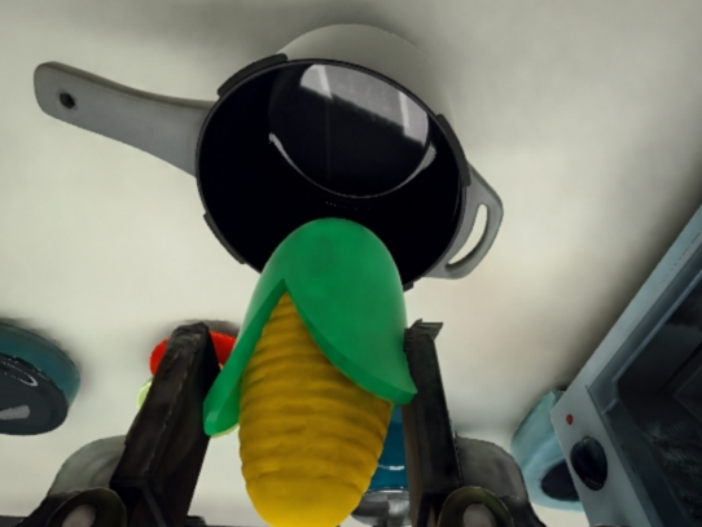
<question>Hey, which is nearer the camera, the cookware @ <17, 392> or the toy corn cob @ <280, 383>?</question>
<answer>The toy corn cob sits closer.</answer>
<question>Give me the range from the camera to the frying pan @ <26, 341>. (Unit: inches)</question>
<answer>About 14.0in from the camera.</answer>
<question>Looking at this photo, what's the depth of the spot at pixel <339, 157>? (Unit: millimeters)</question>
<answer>Estimated at 259mm.</answer>
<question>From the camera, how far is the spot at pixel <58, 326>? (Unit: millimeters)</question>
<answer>Around 361mm.</answer>
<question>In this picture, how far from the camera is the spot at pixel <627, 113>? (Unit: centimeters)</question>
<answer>Roughly 25.2cm.</answer>
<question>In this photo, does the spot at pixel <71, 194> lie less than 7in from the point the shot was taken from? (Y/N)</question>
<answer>N</answer>
